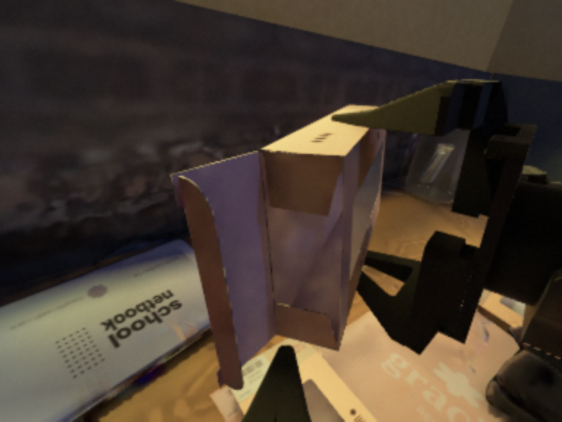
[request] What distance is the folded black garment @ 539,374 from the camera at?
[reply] Roughly 34.5 centimetres.
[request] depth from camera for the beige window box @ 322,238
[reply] Roughly 21.8 centimetres.
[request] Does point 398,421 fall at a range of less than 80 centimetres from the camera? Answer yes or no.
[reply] Yes.
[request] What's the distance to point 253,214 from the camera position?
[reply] Roughly 11.6 centimetres.
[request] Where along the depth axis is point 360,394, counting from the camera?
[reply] Roughly 36.2 centimetres.
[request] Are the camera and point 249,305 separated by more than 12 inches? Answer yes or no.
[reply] No.
